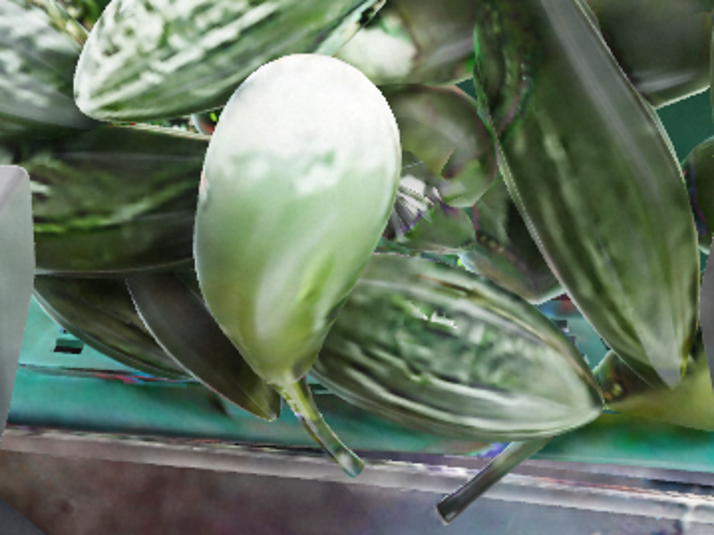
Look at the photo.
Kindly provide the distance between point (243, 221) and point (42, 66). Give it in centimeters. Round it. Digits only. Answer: 6
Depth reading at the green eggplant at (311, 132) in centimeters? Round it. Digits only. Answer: 26
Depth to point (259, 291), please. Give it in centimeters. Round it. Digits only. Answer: 27
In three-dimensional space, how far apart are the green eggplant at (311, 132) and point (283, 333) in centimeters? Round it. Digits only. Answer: 4
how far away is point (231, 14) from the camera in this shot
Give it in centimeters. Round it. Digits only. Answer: 27
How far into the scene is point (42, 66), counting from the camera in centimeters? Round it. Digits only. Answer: 28
